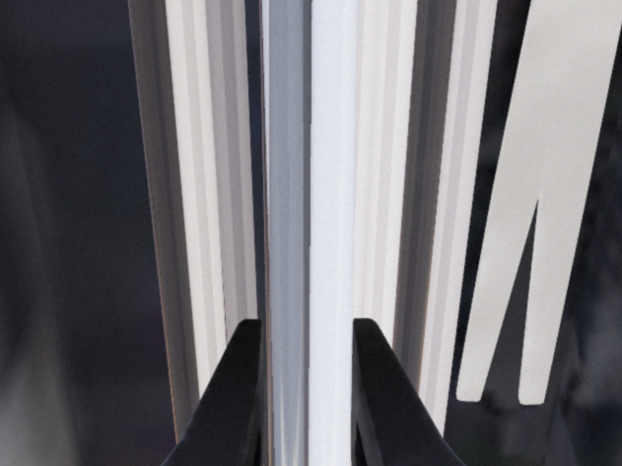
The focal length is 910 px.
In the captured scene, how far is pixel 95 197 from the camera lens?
164 mm

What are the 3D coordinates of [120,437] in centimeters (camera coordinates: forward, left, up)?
(19.8, 4.2, -4.5)

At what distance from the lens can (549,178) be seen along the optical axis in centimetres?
15.6

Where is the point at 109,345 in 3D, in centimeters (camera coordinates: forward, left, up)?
(18.3, 4.1, -2.3)

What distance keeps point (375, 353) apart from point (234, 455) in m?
0.029

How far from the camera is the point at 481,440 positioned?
199 mm

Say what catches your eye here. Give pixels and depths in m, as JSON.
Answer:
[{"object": "straw", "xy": [324, 165], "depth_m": 0.123}]

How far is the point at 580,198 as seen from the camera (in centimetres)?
15.9

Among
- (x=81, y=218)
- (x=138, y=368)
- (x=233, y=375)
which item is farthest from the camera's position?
(x=138, y=368)

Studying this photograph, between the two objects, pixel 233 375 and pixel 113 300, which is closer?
pixel 233 375

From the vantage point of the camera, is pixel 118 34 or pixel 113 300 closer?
pixel 118 34

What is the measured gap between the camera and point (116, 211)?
16.5 centimetres

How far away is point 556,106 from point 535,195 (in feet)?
0.060

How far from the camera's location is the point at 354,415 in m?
0.130

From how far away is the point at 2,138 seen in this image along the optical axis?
0.148m

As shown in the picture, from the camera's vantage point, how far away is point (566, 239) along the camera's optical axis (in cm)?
16.4

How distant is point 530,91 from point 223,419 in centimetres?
7.6

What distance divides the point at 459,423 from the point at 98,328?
0.080 m
